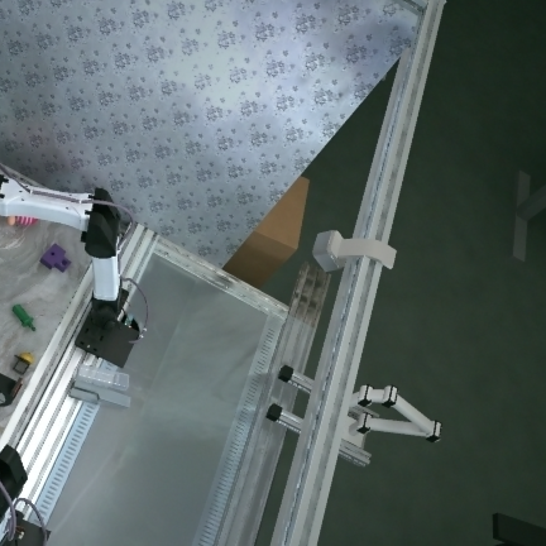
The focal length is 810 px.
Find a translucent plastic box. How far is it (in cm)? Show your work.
Position in the image: (119, 382)
Opposite edges: (77, 371), (128, 383)
Size in pixels = sqrt((128 - 77)**2 + (383 - 371)**2) = 52 px
Physical size ~ 12.6 cm
Distance = focal length * physical size / size in pixels = 810 * 12.6 / 52 = 196.3 cm
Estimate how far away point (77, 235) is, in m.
2.091
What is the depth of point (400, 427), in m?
2.022
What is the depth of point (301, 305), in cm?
227.5
